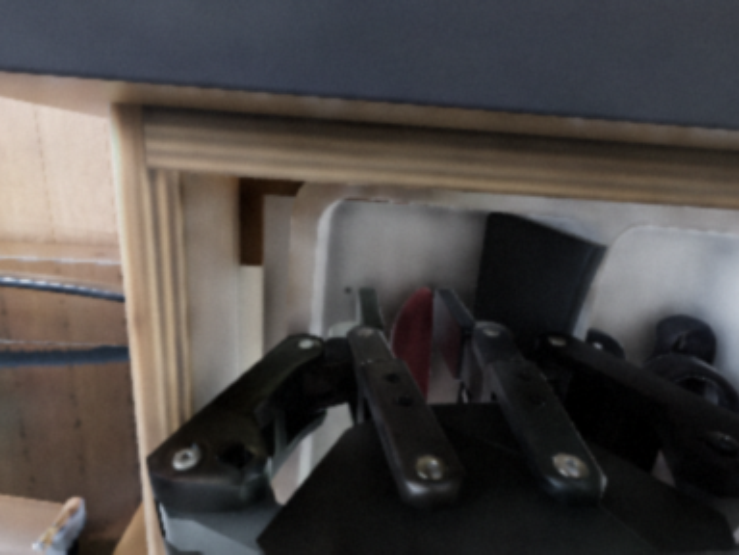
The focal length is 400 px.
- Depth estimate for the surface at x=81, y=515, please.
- 19.4 cm
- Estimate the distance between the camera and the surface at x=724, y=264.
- 17.9 cm
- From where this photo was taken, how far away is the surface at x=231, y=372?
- 12.3 cm
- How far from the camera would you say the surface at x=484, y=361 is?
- 11.4 cm
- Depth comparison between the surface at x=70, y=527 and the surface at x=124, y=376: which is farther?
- The surface at x=124, y=376
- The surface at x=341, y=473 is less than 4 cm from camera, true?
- No
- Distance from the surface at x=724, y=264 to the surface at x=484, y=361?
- 14.0 cm
